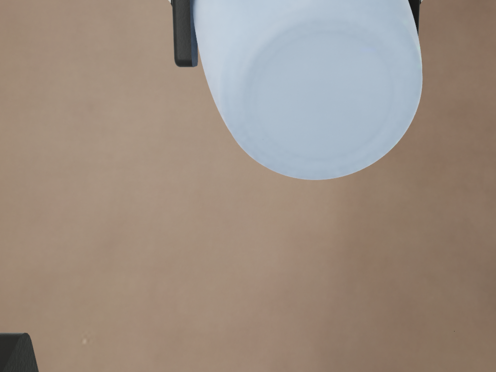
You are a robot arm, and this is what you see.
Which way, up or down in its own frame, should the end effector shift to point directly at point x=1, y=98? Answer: Down.
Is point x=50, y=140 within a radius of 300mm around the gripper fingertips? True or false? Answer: False.
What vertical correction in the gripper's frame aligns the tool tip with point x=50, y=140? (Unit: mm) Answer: Down: 122mm.
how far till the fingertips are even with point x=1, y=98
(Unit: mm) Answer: About 369mm.
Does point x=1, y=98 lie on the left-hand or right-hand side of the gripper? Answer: Left.
